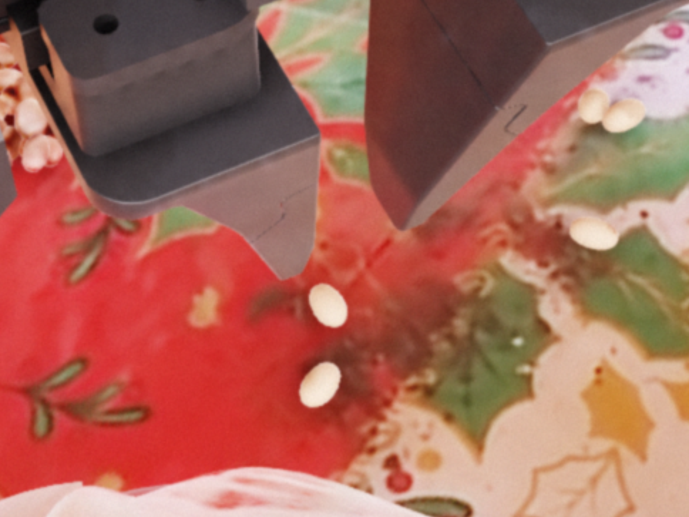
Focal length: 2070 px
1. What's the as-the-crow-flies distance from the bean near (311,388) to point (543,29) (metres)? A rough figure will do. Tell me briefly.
Best guess: 0.12 m.
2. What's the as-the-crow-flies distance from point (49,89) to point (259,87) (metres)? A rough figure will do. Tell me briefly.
Best guess: 0.03 m.
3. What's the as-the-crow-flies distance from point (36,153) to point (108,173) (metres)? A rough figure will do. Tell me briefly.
Best guess: 0.15 m.
